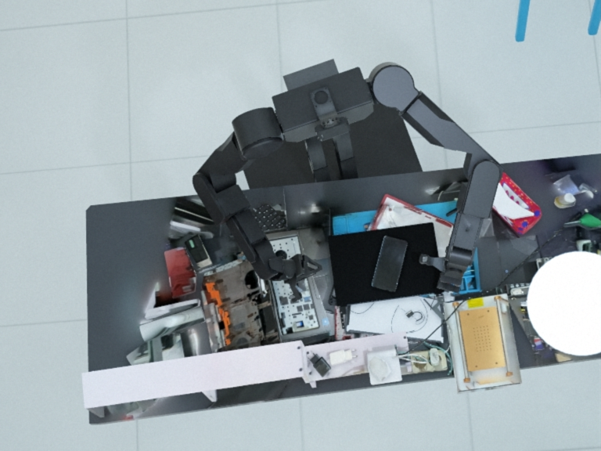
The camera's distance to the black laptop screen @ <346, 257> comes out to 4.36 m.
The camera is separated from the black smartphone @ <395, 260> by 4.34 m.
Between the white desk shelf @ <144, 379> and the screen separator machine @ <472, 331>, the distance is 0.99 m.
In this image, the depth of the white desk shelf @ <144, 379> is roughly 4.14 m.
